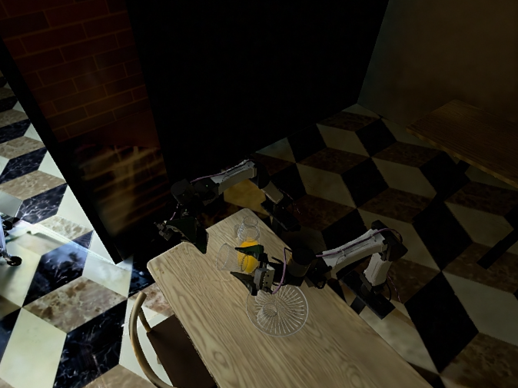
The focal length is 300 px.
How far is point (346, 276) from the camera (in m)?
1.28
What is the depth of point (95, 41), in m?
1.30
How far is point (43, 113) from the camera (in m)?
1.36
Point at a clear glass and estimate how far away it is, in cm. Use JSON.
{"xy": [227, 259], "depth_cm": 91.7}
